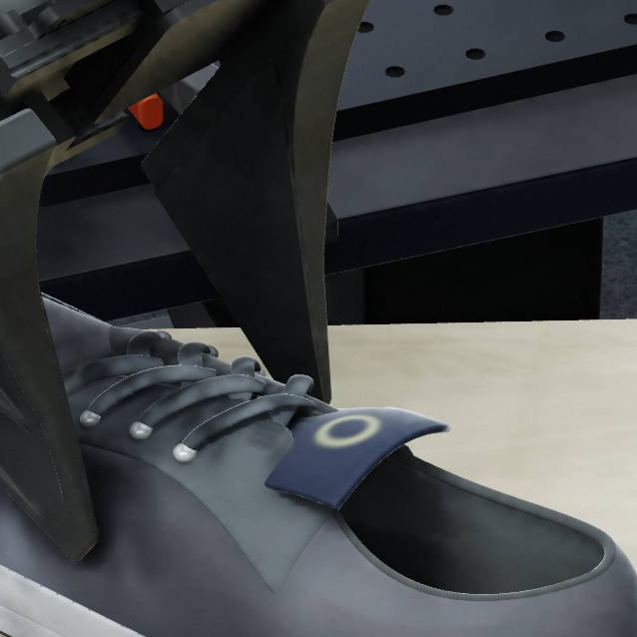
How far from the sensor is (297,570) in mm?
983

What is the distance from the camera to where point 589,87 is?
4.160ft

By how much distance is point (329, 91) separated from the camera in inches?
40.09

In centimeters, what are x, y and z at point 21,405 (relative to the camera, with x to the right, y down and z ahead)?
(-6.9, 2.0, 99.2)

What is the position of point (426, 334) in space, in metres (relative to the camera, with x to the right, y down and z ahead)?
(0.029, 0.004, 1.135)

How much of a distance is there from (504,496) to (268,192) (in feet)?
0.324

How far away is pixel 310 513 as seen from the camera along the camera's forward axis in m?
0.984

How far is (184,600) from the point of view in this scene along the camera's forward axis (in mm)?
997

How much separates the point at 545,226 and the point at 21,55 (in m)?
0.320

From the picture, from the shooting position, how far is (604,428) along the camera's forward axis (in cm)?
110.3

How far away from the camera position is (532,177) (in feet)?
4.042

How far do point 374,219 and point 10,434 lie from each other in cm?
24.2

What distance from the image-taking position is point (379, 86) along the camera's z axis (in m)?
1.251

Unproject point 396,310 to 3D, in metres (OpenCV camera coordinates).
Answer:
(0.025, -0.003, 1.345)

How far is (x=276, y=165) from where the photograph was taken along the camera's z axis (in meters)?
1.024
